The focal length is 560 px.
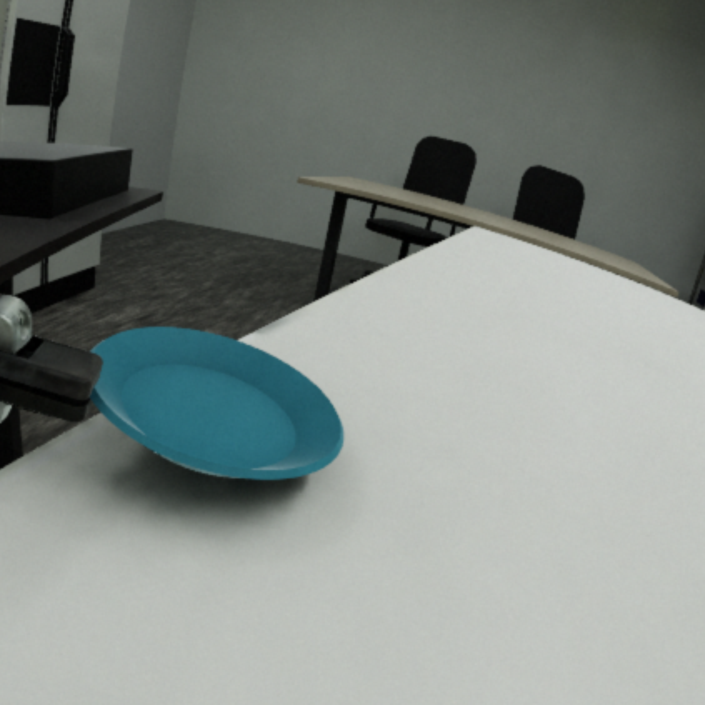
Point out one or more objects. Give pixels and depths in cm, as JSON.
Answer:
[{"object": "blue dish", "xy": [255, 405], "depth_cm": 21.2}]

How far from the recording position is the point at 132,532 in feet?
0.493

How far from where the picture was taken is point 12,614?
11.0 centimetres

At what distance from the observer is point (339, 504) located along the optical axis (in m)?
0.189

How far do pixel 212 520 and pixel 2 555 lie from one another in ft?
0.218

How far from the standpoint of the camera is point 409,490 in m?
0.206

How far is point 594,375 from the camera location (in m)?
0.404

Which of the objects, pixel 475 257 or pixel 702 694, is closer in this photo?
pixel 702 694

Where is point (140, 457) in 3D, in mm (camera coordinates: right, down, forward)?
(-76, 37, 186)

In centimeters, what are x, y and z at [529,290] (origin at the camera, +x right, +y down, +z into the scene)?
(21.6, -7.8, 65.8)

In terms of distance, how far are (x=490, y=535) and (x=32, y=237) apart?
660 millimetres

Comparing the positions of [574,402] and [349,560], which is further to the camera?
[574,402]

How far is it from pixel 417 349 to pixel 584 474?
0.142 meters

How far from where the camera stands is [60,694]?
9.5 cm

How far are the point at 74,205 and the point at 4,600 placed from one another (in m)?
0.825

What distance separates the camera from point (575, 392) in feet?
1.172

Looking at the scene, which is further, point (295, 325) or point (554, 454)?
point (295, 325)

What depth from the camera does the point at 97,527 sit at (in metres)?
0.148
